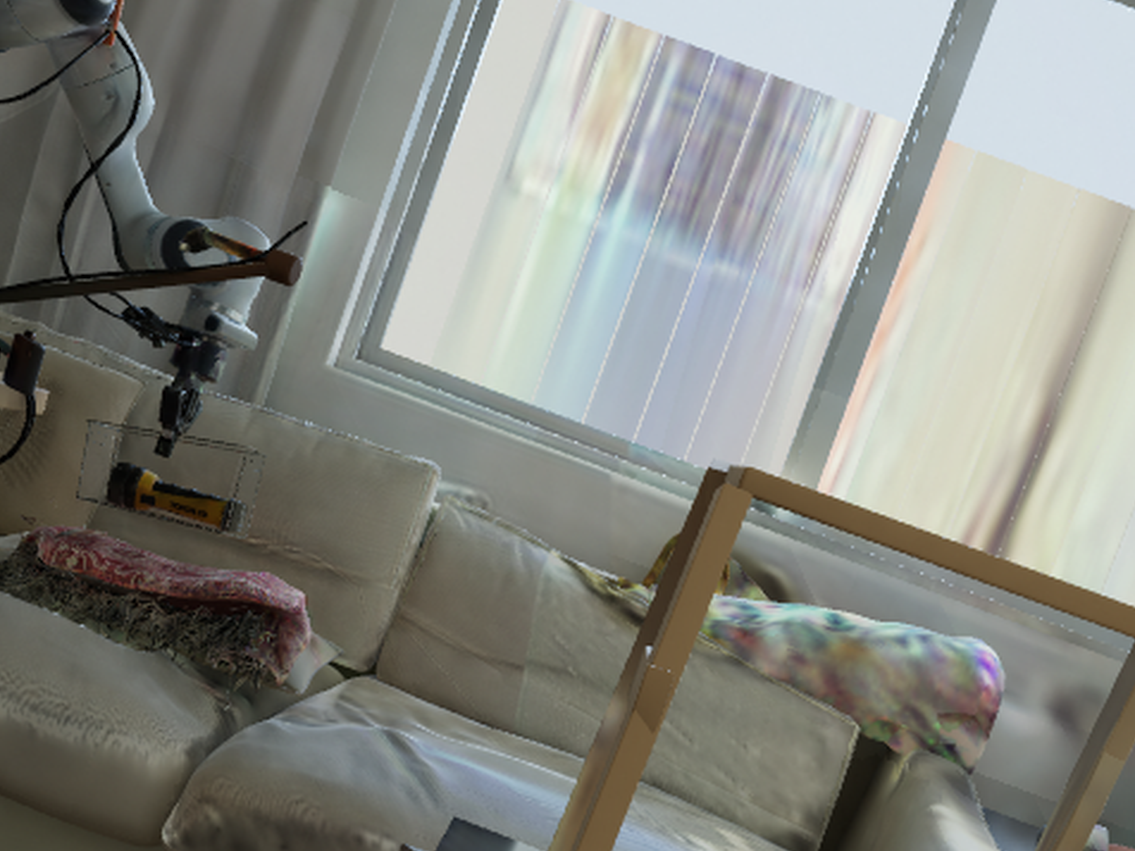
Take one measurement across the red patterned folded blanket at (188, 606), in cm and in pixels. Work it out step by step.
True span ~ 43.6 cm
Edges: (21, 539), (302, 652)
Apparent span = sqrt((302 - 21)**2 + (652 - 539)**2) = 303 px
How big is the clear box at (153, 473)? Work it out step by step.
True span ~ 25.3 cm
Edges: (84, 460), (257, 494)
Apparent span = sqrt((257 - 84)**2 + (494 - 460)**2) = 176 px
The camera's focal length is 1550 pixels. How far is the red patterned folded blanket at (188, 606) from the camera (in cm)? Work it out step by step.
Distance = focal length * true span / apparent span = 1550 * 43.6 / 303 = 223.0 cm
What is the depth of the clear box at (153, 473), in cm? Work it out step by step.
Distance = focal length * true span / apparent span = 1550 * 25.3 / 176 = 222.8 cm
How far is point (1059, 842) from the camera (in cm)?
133.3
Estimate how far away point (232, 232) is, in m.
2.215
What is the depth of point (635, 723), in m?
1.032
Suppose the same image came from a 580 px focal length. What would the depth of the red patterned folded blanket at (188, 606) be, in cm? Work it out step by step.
Distance = focal length * true span / apparent span = 580 * 43.6 / 303 = 83.5 cm
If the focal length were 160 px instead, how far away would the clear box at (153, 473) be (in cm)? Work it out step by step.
Distance = focal length * true span / apparent span = 160 * 25.3 / 176 = 23.0 cm
